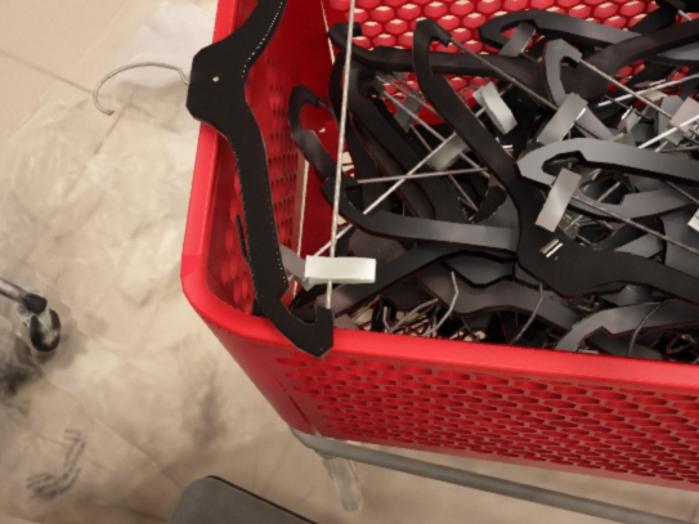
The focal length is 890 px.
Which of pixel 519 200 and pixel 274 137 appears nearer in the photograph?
pixel 519 200

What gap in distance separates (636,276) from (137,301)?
1.099 meters

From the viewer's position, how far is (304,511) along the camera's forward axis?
1435mm

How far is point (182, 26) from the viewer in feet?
5.926

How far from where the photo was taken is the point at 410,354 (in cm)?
57.2

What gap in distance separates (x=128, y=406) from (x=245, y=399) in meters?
0.207

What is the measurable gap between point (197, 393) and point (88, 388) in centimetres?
19.9

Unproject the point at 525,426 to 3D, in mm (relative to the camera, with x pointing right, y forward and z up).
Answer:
(148, 742, -138)

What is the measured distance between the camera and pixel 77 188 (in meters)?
1.662

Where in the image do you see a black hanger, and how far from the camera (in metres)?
(391, 278), 0.724 metres

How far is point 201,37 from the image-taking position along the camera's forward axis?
5.885 feet

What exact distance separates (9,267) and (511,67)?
3.881 ft

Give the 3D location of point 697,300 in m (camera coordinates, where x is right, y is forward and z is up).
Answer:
(0.261, 0.666, -0.029)

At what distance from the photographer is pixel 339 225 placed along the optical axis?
1031 mm

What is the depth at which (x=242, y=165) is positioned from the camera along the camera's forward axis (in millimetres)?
634

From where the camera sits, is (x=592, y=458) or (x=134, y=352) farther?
(x=134, y=352)

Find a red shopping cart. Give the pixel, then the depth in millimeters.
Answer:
[489, 397], 665 millimeters

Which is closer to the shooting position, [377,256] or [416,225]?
[416,225]

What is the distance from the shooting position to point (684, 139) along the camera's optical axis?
31.30 inches
